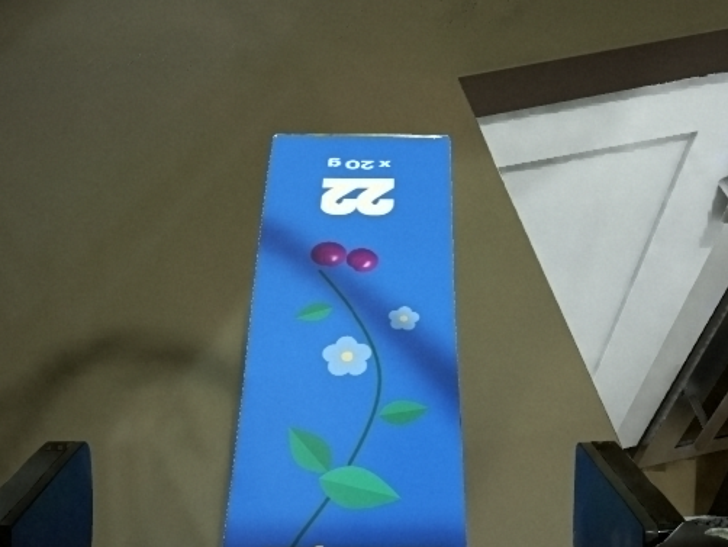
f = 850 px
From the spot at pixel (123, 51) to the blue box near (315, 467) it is 42.5 cm.
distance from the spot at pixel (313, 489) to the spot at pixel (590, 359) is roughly 77.4 cm
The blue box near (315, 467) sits 20.6 cm from the camera.
